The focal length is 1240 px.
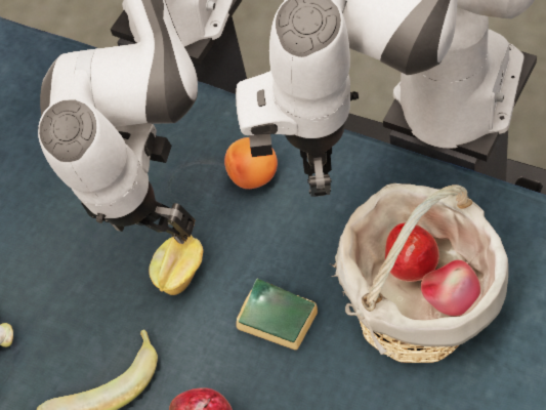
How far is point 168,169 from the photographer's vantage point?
1.925m

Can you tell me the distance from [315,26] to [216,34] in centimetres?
76.2

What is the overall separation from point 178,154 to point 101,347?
1.117ft

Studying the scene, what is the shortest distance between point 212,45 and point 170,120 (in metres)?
0.620

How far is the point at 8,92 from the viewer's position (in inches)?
80.72

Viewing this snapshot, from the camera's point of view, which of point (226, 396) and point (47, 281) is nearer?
point (226, 396)

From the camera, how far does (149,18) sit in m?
1.450

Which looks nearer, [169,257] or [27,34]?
[169,257]

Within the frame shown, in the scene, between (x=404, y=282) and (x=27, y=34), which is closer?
(x=404, y=282)

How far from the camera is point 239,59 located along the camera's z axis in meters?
2.200

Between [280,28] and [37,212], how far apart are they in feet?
2.441

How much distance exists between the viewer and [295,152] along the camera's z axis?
1.911m

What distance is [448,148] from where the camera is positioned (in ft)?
6.161

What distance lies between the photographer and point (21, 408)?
174.0 cm

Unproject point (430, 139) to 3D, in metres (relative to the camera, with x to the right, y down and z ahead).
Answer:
(0.237, -0.098, 1.867)

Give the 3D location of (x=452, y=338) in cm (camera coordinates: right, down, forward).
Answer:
(23.4, 17.4, 161.9)

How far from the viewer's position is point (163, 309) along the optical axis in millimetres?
1794
